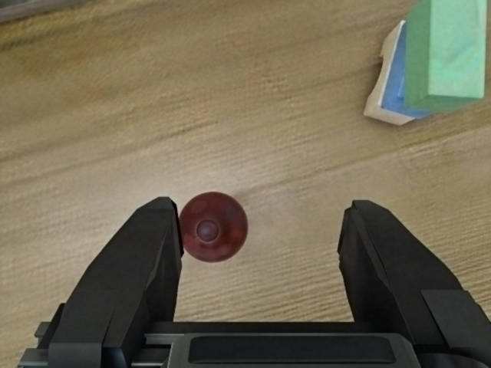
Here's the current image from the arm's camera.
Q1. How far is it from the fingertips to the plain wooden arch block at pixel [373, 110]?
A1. 17.9 centimeters

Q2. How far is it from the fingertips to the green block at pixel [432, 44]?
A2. 14.5 centimeters

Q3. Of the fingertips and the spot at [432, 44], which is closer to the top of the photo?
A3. the spot at [432, 44]

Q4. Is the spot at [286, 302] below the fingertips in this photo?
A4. yes

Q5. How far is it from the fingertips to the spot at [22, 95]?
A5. 24.3 centimeters

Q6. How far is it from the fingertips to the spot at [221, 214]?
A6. 4.0 centimeters

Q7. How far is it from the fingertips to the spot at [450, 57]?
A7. 14.7 centimeters

